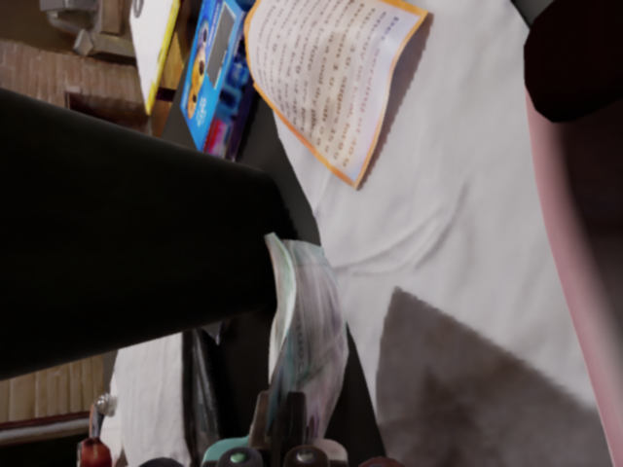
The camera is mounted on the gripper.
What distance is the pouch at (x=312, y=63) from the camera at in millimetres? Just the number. 401
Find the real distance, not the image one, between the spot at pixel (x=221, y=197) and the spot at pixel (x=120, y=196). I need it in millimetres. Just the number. 98
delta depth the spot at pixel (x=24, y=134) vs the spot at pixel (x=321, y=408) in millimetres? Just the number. 132
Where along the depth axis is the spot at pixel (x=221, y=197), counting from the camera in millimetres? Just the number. 467
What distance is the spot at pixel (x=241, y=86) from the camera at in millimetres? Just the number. 571
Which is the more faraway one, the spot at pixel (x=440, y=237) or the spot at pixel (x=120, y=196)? spot at pixel (x=120, y=196)
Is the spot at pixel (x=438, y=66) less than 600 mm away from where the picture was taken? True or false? True
